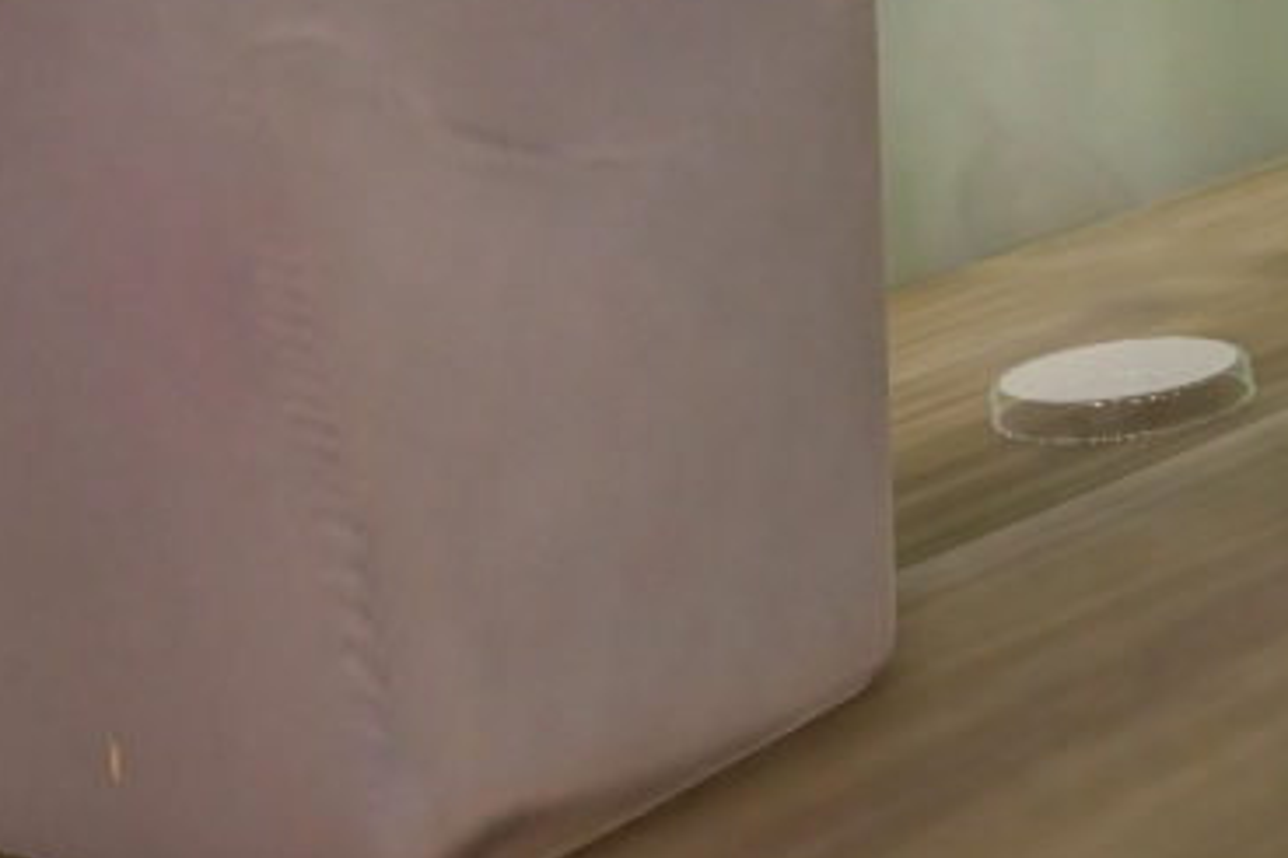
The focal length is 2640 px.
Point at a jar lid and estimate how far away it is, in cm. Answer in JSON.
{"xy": [1076, 407], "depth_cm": 69.5}
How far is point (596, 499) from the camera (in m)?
0.478
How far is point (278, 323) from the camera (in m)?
0.433
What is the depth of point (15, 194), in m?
0.446
